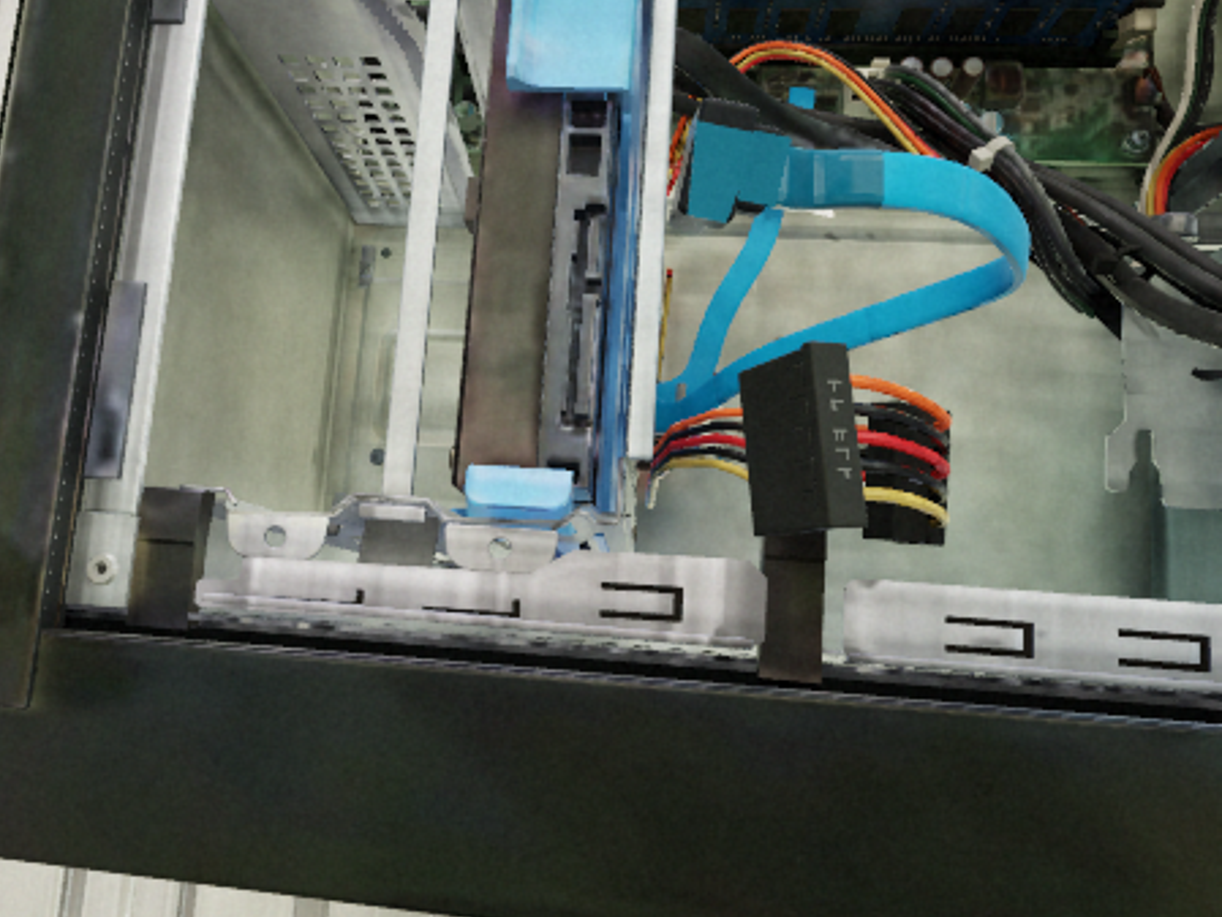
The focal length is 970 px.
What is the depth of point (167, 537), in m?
0.147
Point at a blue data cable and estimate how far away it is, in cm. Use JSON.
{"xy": [722, 151], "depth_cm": 11.3}
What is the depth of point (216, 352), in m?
0.231
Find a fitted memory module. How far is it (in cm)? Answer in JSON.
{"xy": [956, 17], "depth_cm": 28.3}
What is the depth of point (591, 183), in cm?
16.6
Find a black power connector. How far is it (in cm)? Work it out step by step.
Position in the image: (782, 395)
Opposite edges: (795, 533), (806, 342)
Size in pixels = sqrt((806 - 795)^2 + (533 - 342)^2) = 191 px
Actual size ≈ 2.5 cm
Distance from the camera = focal length * actual size / size in pixels = 970 * 2.5 / 191 = 12.7 cm
